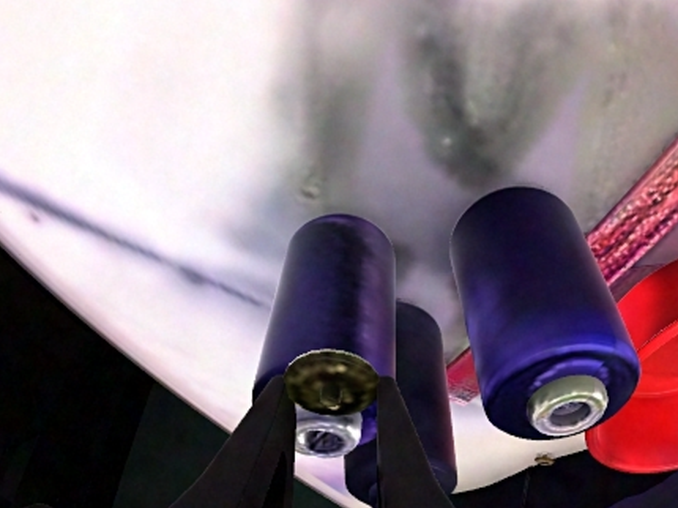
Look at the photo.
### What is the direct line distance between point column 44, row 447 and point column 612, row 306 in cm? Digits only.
63.7

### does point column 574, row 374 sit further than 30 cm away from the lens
nope

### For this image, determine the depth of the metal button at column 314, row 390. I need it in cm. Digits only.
9.4

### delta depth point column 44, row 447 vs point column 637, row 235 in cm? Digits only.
32.4

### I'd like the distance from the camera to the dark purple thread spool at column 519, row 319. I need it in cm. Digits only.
14.4

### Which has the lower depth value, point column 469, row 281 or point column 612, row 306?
point column 612, row 306

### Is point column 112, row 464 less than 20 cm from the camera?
nope

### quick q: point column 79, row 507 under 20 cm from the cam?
nope

